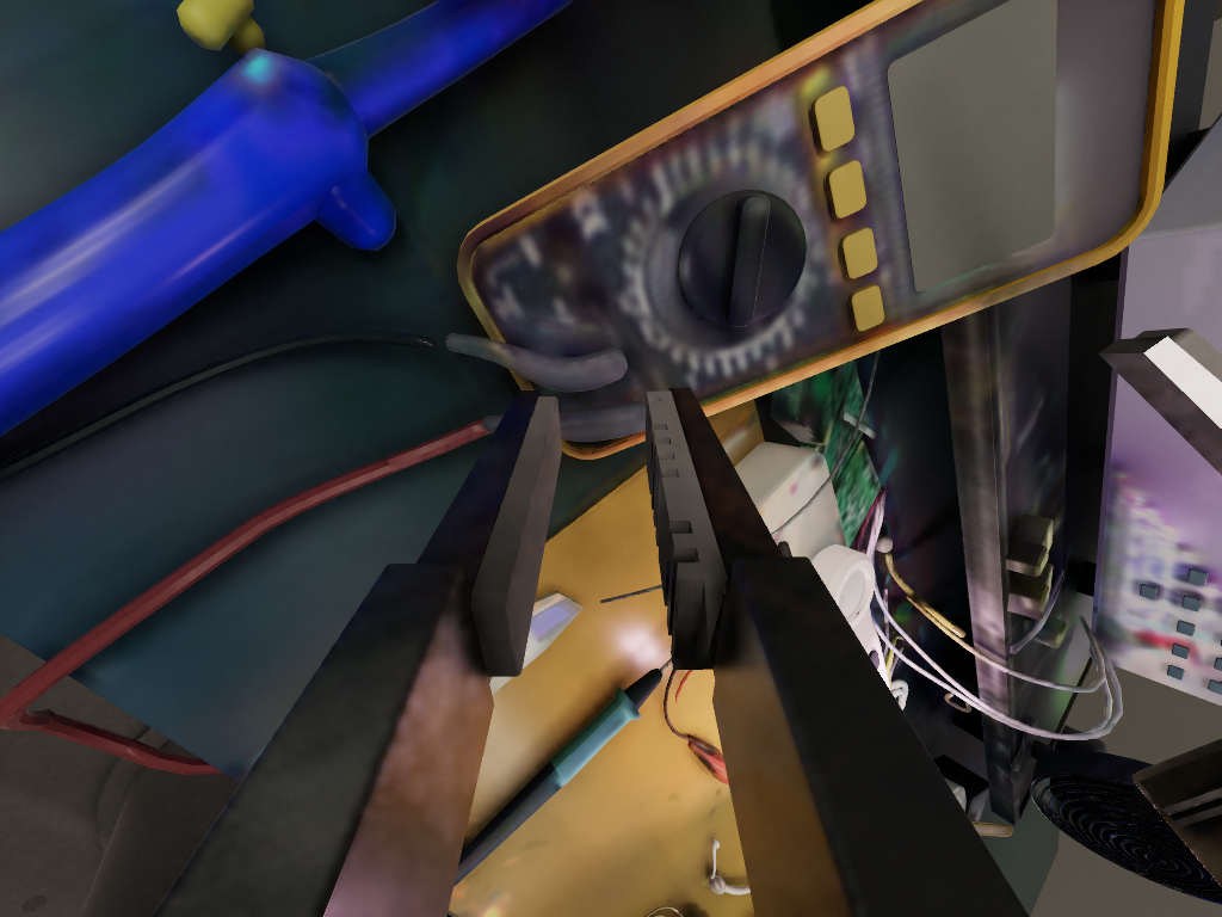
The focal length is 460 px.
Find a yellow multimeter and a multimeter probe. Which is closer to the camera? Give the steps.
Yellow multimeter: at (807, 227), depth ~ 13.0 cm
Multimeter probe: at (563, 758), depth ~ 20.6 cm
Depths: 13.0 < 20.6
Closer to the camera: yellow multimeter
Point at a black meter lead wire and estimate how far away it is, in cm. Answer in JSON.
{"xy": [25, 463], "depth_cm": 10.8}
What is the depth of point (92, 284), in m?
0.093
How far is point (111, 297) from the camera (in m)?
0.095
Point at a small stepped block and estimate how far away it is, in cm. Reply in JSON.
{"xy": [1030, 553], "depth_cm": 25.4}
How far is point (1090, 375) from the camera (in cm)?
29.9
